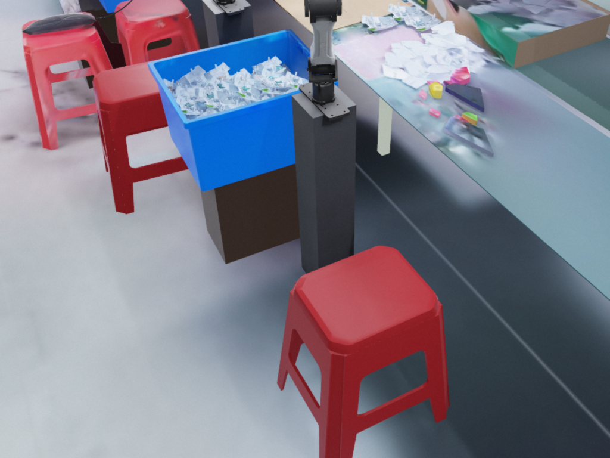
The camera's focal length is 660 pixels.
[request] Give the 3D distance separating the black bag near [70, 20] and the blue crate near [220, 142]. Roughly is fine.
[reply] As the crow flies, the black bag near [70, 20] to the blue crate near [220, 142] is 1.3 meters.
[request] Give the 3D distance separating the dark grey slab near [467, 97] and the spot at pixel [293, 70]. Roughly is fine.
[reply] As the crow flies, the dark grey slab near [467, 97] to the spot at pixel [293, 70] is 0.8 meters.
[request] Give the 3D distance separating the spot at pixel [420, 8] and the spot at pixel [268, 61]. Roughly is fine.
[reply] As the crow flies, the spot at pixel [420, 8] to the spot at pixel [268, 61] is 0.6 meters.
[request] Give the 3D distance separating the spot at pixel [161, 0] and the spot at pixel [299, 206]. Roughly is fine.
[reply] As the crow flies, the spot at pixel [161, 0] to the spot at pixel [299, 206] is 1.5 meters.
